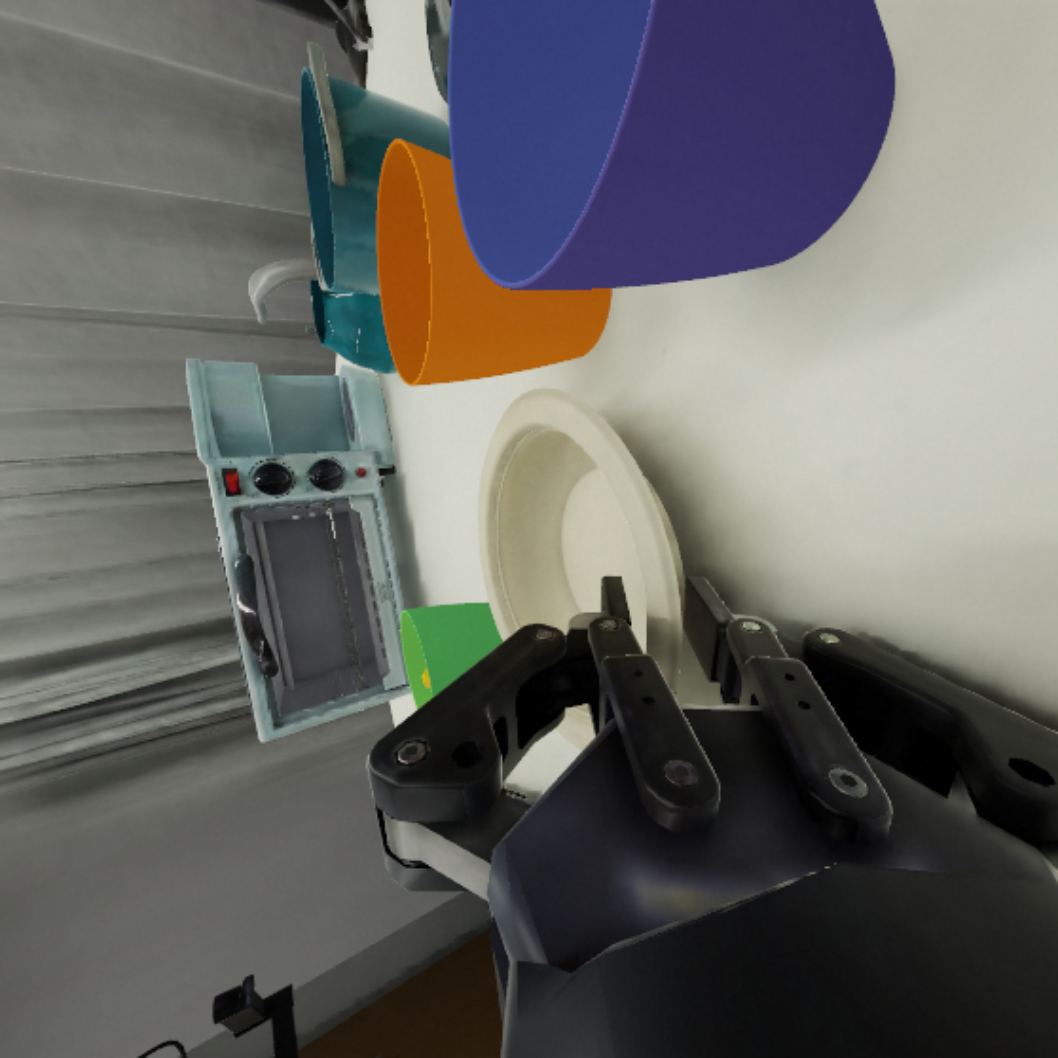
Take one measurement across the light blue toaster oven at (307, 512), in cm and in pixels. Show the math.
Actual size: about 46.7 cm
Edges: (280, 375), (348, 714)
Size in the image = sqrt((348 - 280)^2 + (714 - 375)^2) = 346 px
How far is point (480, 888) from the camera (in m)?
0.073
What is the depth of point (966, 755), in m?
0.085
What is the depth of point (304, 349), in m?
1.170
